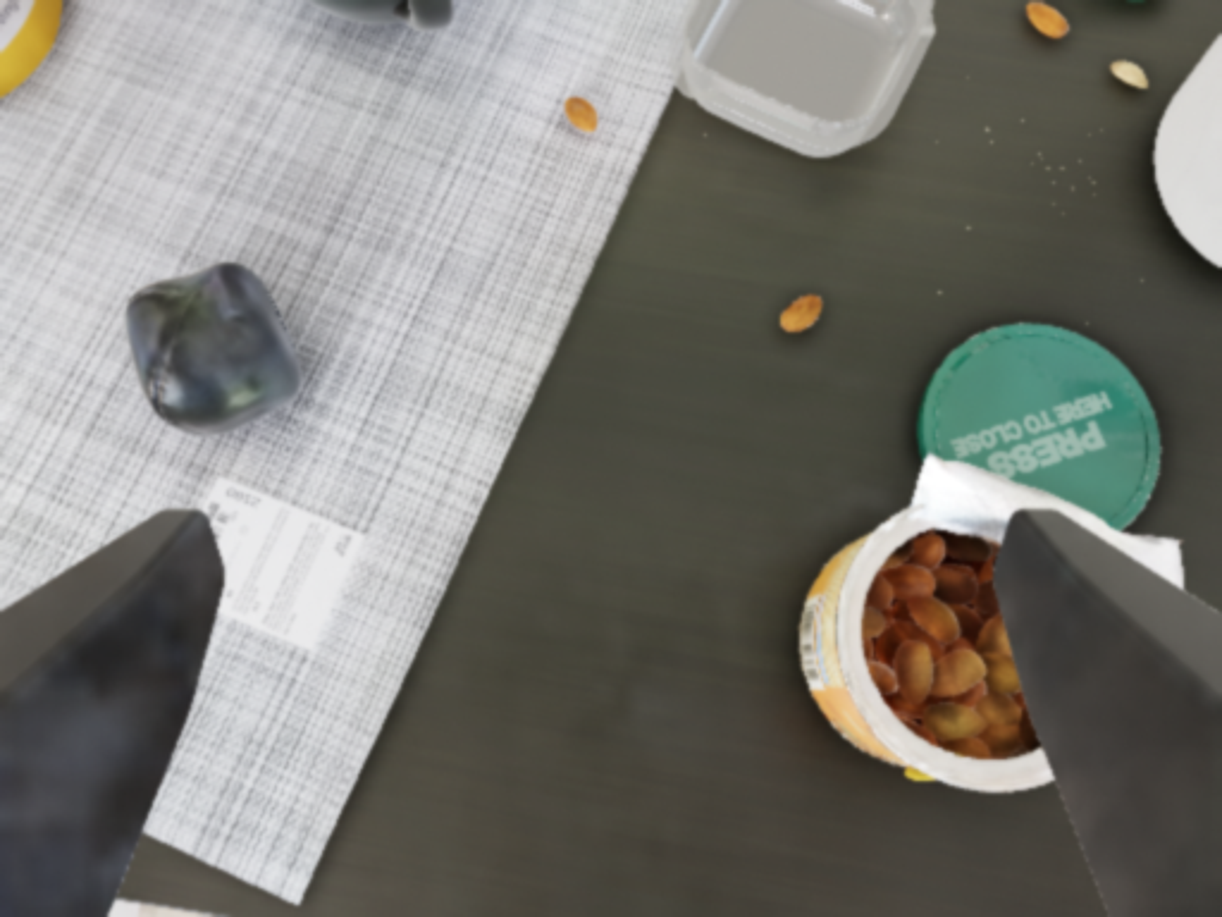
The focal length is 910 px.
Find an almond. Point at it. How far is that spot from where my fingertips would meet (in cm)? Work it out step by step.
Where the fingertips would meet: pixel (608, 546), depth ≈ 9.9 cm
Almond: pixel (958, 674), depth ≈ 28.6 cm
Ahead = object depth - fingertip depth = 28.6 - 9.9 = 18.7 cm
Right of the fingertips ≈ 10.9 cm
Down from the fingertips ≈ 5.8 cm
Distance = √(ahead² + right² + down²) = √(18.7² + 10.9² + 5.8²) = 22.4 cm
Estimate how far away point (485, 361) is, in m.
0.35
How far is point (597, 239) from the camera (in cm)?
36.2
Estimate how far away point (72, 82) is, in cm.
38.1
